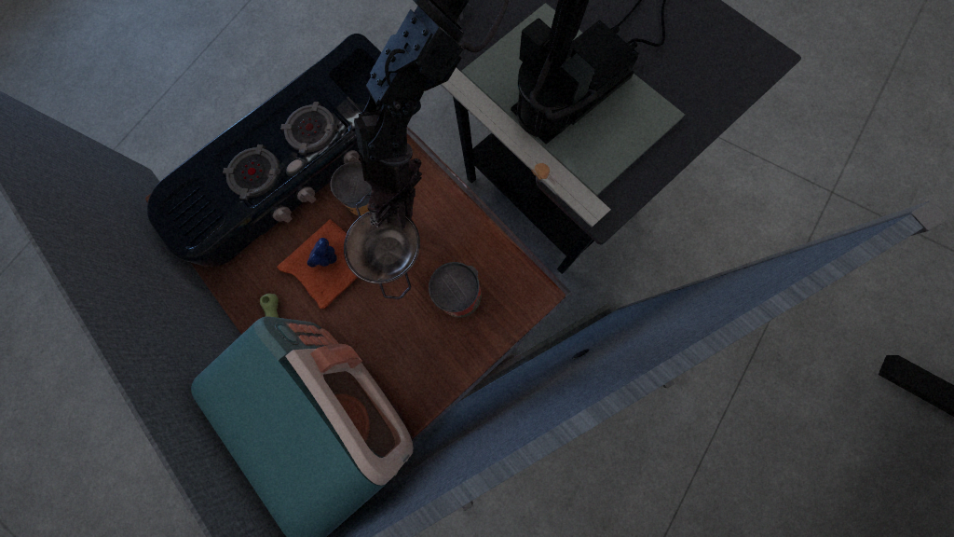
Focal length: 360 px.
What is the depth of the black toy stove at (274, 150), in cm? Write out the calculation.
Actual size ≈ 18.1 cm
Opposite edges: (247, 114), (313, 202)
Size in pixels = sqrt((313 - 247)^2 + (202 - 114)^2) = 110 px
Depth = focal length * actual size / size in pixels = 360 * 18.1 / 110 = 59.2 cm
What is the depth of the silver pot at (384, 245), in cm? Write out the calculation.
Actual size ≈ 9.6 cm
Opposite edges: (345, 236), (416, 258)
Size in pixels = sqrt((416 - 345)^2 + (258 - 236)^2) = 74 px
Depth = focal length * actual size / size in pixels = 360 * 9.6 / 74 = 46.7 cm
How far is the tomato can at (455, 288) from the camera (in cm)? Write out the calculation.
Actual size ≈ 7.6 cm
Opposite edges: (455, 262), (455, 316)
Size in pixels = 316 - 262 = 54 px
Depth = focal length * actual size / size in pixels = 360 * 7.6 / 54 = 50.7 cm
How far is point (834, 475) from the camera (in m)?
1.044
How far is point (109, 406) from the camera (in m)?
1.205
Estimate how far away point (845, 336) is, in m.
1.126
